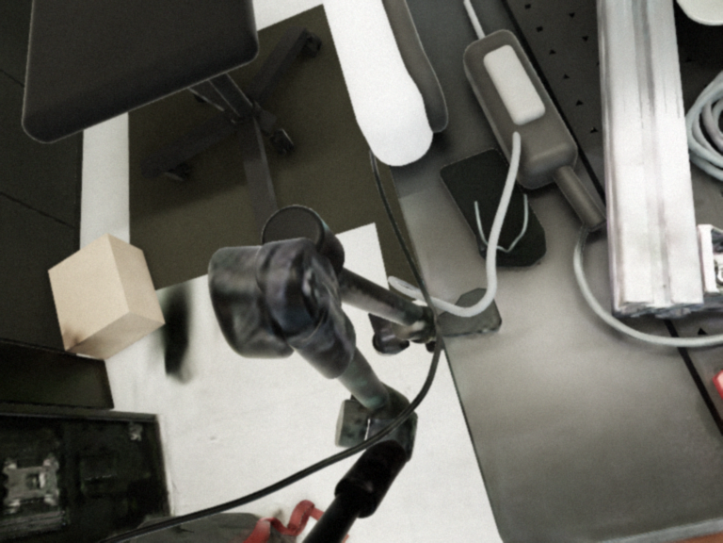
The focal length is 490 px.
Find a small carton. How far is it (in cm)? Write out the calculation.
Pixel: (116, 292)
Opposite edges: (86, 246), (119, 351)
Size in pixels = sqrt((119 - 86)^2 + (351 - 246)^2) = 110 px
Actual size ≈ 28.2 cm
Depth = focal length * actual size / size in pixels = 490 * 28.2 / 110 = 125.6 cm
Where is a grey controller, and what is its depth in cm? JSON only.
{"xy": [541, 123], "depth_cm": 33.9}
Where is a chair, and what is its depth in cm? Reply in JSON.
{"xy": [143, 39], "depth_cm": 91.1}
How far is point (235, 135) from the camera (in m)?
1.406
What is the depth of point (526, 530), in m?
0.301
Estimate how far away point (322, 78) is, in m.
1.377
